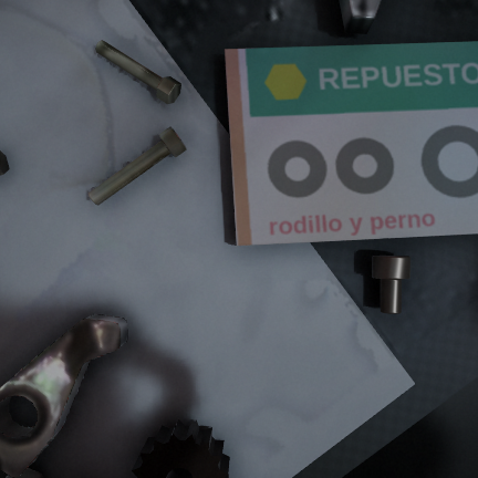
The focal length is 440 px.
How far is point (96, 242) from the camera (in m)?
0.156
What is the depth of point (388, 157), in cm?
15.3
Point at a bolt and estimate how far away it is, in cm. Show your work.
Pixel: (169, 141)
Opposite edges: (91, 200), (179, 137)
Size in the image = sqrt((179 - 91)**2 + (200 - 137)**2) = 108 px
Actual size ~ 3.7 cm
Depth = focal length * actual size / size in the image = 440 * 3.7 / 108 = 15.1 cm
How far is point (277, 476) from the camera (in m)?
0.158
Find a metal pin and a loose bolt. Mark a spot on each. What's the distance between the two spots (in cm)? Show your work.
Metal pin: at (397, 269), depth ~ 14.8 cm
Loose bolt: at (163, 92), depth ~ 15.0 cm
Difference across the image ~ 9.9 cm
Depth difference = 15.0 - 14.8 = 0.2 cm
Total distance = sqrt(difference across the image**2 + depth difference**2) = sqrt(9.9**2 + 0.2**2) = 9.9 cm
